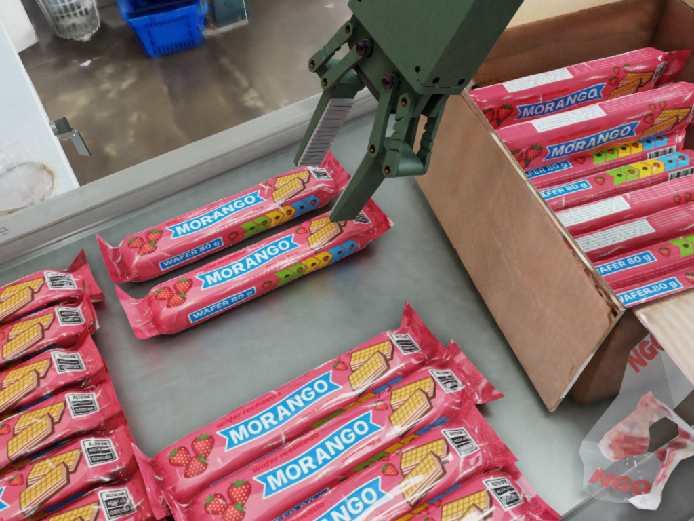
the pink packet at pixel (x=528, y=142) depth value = 54.7 cm.
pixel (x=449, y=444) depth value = 43.9 cm.
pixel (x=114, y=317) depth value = 55.5 cm.
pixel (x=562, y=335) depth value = 44.2 cm.
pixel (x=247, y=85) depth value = 230.9 cm.
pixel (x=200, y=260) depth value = 59.2 cm.
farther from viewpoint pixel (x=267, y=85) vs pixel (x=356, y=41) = Pixel (x=267, y=85).
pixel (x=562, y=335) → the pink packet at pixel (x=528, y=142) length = 18.3 cm.
